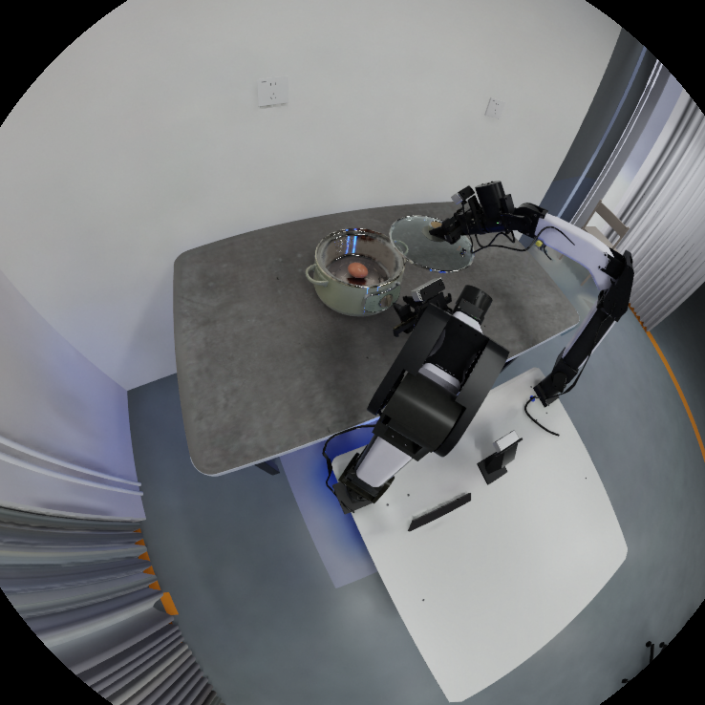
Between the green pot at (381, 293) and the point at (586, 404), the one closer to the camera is the green pot at (381, 293).
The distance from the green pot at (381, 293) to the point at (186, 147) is 705 millimetres.
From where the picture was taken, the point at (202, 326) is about 741 millimetres away.
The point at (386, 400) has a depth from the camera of 258 millimetres.
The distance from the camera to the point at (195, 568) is 965 millimetres.
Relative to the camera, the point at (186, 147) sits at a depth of 592 millimetres.
